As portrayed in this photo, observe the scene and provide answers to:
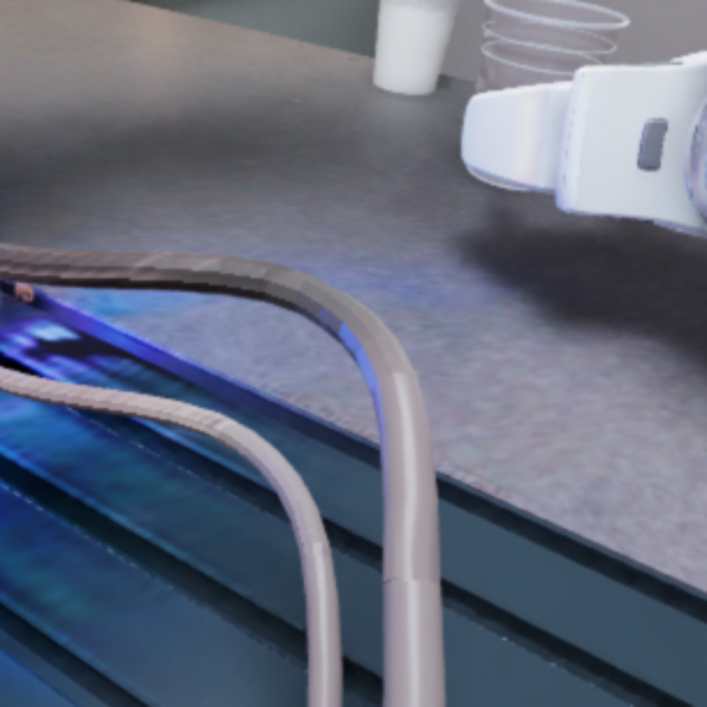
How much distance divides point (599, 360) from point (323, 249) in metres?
0.165

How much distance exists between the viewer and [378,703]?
0.230 m

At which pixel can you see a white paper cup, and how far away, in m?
(416, 61), 0.722 m

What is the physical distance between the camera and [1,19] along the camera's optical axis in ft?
2.604

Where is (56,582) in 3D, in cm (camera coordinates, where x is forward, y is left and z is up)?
(22.8, 9.5, -7.3)

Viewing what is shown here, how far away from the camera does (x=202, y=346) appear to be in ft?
1.119

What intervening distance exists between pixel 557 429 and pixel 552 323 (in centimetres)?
9.2

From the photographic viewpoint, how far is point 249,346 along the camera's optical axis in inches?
13.65

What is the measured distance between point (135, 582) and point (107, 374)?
0.363ft

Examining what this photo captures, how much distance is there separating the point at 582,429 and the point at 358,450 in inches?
3.91

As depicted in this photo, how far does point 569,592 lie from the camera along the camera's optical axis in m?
0.261

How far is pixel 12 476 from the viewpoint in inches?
10.79

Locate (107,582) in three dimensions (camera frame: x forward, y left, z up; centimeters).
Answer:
(23.1, 7.9, -7.3)

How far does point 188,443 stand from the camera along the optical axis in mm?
288

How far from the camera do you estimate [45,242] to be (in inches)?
15.72
